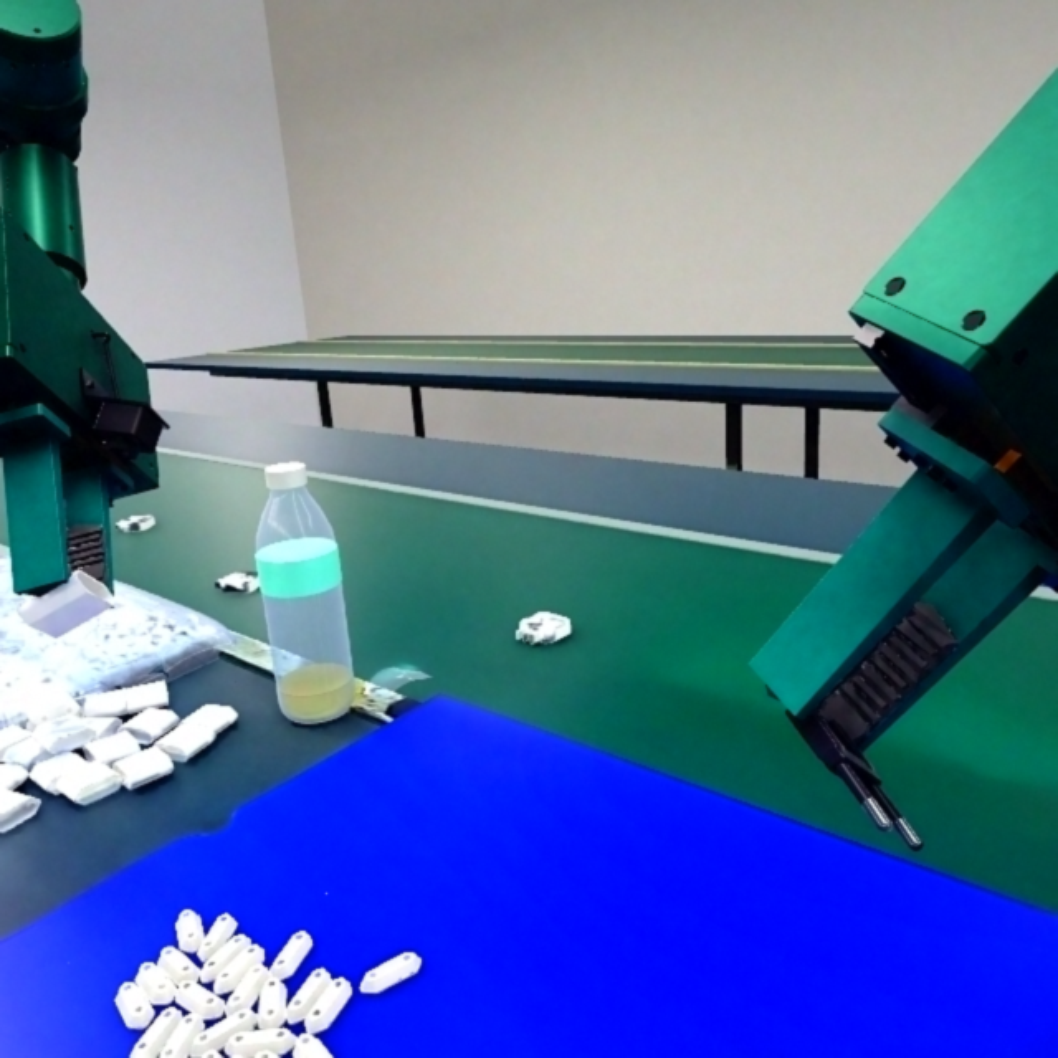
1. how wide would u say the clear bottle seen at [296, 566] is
0.060 m
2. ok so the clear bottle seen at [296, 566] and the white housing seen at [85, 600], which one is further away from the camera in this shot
the clear bottle
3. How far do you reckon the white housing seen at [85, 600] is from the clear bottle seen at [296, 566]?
0.252 m
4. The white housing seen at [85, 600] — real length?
0.040 m
